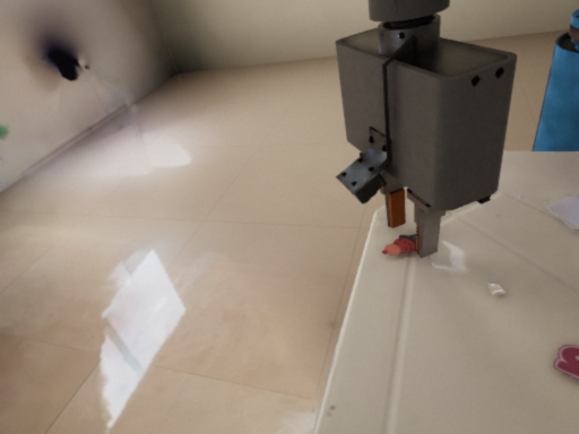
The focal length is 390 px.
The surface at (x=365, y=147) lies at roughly 307 mm from the camera.
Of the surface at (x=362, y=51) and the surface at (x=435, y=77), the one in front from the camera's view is the surface at (x=435, y=77).
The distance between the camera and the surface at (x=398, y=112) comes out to 242 mm.
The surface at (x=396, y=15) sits 218 mm from the camera.
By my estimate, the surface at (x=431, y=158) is 226 mm from the camera.
